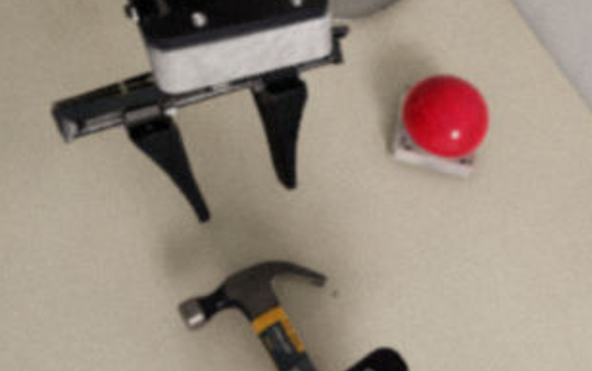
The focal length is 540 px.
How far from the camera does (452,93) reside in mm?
492

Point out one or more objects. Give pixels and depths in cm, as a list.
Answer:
- red button (454, 118): 48.6 cm

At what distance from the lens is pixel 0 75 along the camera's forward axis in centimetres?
56.1

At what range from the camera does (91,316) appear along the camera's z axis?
47.4 cm

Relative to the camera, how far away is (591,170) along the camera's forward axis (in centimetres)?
55.5

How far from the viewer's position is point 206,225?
0.51m

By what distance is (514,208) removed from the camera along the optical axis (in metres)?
0.53

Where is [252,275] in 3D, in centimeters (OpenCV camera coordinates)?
(-2.9, 6.9, 43.7)

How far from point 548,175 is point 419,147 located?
0.16 meters

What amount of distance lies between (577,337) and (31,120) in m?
0.54

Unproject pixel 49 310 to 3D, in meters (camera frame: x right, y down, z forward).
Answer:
(-0.186, 0.096, 0.475)

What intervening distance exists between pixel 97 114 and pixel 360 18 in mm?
375

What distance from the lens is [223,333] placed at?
0.47m

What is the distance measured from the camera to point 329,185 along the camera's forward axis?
53.1 centimetres

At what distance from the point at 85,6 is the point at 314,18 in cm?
42.8
